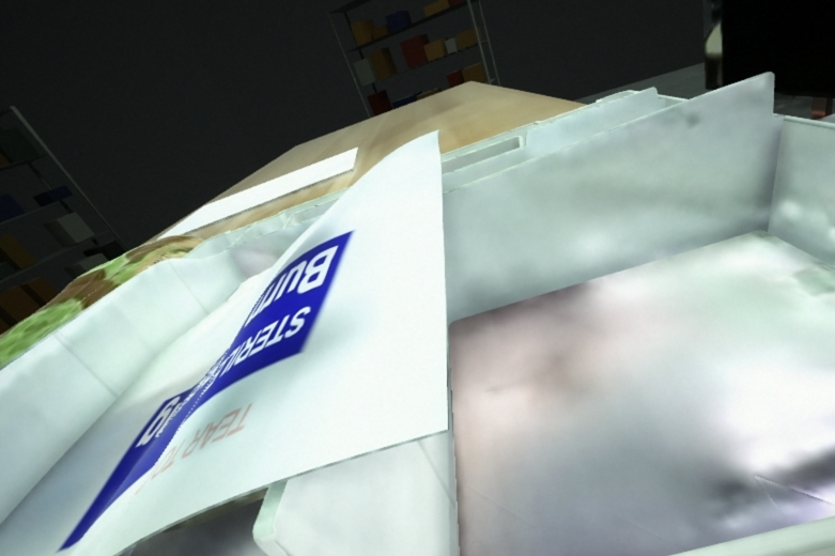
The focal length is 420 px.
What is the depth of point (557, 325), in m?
0.108
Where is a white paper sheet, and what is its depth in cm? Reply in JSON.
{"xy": [244, 199], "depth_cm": 62.2}
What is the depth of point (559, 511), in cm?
6.7
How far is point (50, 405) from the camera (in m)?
0.099
